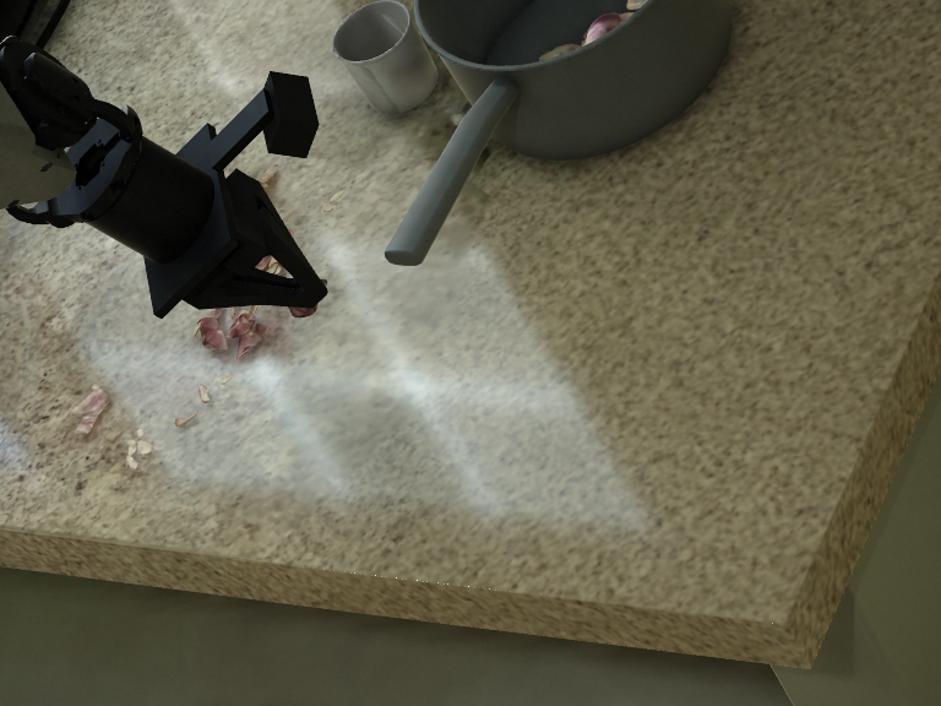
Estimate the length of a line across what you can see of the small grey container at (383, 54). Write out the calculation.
True span ≈ 6.8 cm
Edges: (359, 7), (410, 108)
Apparent span = √((410 - 359)² + (108 - 7)²) = 113 px
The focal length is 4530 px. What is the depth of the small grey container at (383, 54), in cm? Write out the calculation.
Depth = focal length · true span / apparent span = 4530 · 6.8 / 113 = 272.6 cm
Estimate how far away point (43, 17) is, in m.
2.904
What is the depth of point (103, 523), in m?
2.575
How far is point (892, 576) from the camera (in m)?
2.433
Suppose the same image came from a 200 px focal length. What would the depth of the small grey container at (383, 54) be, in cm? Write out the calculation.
Depth = focal length · true span / apparent span = 200 · 6.8 / 113 = 12.0 cm
